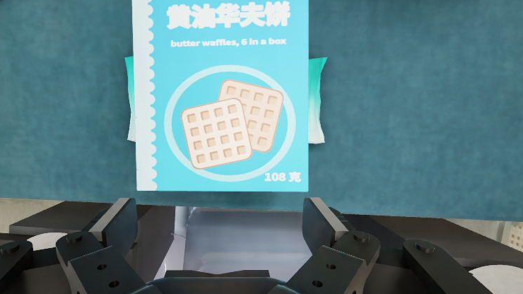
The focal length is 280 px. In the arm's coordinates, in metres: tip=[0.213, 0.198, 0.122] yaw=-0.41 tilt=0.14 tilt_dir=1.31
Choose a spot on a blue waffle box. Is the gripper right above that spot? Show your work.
Blue waffle box: pixel (251, 37)
Going straight down, the gripper lands at: (223, 182)
Error right in the image ~ 0.023 m
Error up in the image ~ 0.113 m
Image right, in the arm's axes = (cos(yaw), sin(yaw)) = (cos(-0.41), sin(-0.41)) = (0.917, -0.399)
Image up, in the arm's axes = (-sin(yaw), cos(yaw)) = (0.399, 0.917)
Move = error right * image right + error up * image up = 0.023 * (0.917, -0.399) + 0.113 * (0.399, 0.917) = (0.066, 0.094) m
Target = tip + move = (0.213, 0.198) + (0.066, 0.094) = (0.279, 0.292) m
Length of the move = sqrt(0.066**2 + 0.094**2) = 0.115 m
Lined up (within 0.02 m)? 0.115 >= 0.02, so no
